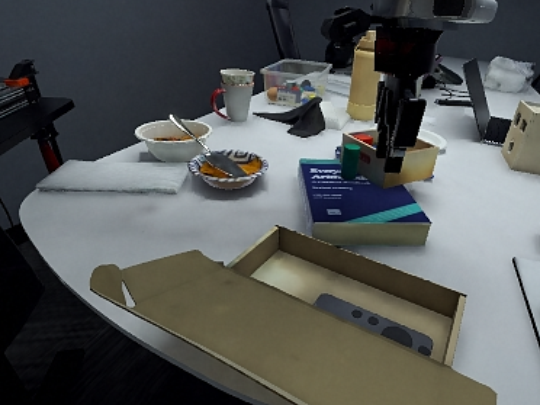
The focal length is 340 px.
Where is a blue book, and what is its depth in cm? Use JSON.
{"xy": [337, 221], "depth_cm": 50.1}
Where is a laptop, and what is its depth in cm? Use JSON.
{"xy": [498, 132], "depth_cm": 108.6}
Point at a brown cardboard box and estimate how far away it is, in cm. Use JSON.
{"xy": [291, 357], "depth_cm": 26.5}
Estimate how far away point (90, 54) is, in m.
1.704
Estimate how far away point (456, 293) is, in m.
0.397
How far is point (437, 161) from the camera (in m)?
0.858
